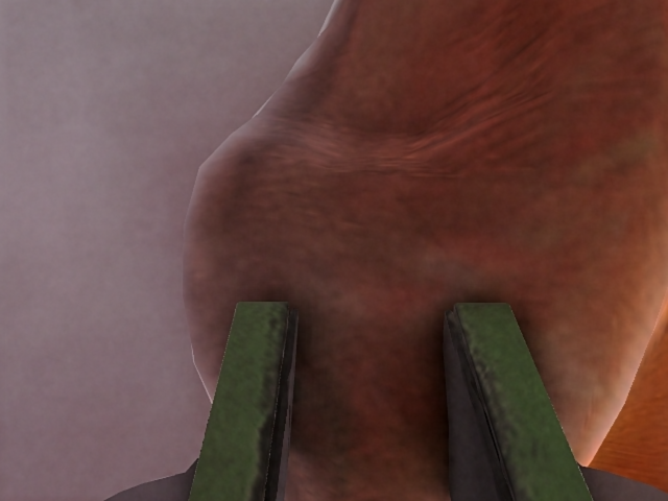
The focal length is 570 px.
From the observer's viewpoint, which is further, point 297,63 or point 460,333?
point 297,63

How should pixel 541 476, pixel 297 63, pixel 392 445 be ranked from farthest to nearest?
1. pixel 297 63
2. pixel 392 445
3. pixel 541 476

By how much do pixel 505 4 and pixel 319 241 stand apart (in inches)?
2.27

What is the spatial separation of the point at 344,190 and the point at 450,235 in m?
0.017

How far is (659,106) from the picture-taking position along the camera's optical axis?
0.079m

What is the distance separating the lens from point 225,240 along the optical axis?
0.087m

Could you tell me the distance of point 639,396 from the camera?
4.06 inches

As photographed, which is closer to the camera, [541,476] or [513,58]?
[541,476]

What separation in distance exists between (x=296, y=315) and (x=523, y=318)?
0.101ft

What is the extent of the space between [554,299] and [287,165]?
0.044 metres

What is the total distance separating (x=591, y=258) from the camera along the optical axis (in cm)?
7.6

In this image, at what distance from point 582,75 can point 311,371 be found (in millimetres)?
58

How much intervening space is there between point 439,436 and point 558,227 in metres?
0.032

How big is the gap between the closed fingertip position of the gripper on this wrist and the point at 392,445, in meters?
0.012

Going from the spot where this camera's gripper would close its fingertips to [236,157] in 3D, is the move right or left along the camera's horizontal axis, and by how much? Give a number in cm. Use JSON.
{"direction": "left", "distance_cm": 2.1}

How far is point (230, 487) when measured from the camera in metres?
0.051

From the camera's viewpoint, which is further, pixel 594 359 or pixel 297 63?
pixel 297 63

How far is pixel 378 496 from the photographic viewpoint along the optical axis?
0.254 feet

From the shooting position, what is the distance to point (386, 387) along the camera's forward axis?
0.077 meters

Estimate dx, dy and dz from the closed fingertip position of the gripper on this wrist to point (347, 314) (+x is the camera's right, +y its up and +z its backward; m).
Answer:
(-0.003, 0.008, 0.003)

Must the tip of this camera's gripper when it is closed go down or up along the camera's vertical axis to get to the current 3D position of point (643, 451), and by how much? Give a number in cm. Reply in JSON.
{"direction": "down", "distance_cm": 2.1}

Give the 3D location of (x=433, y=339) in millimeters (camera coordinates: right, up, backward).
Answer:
(14, -12, -79)

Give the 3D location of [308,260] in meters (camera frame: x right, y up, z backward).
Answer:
(-0.004, -0.001, -0.081)

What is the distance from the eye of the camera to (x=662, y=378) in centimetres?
10.3

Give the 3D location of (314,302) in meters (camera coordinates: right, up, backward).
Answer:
(-0.003, -0.007, -0.080)

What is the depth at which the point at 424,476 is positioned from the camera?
7.6 cm

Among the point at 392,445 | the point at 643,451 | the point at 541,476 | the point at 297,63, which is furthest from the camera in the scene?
the point at 297,63
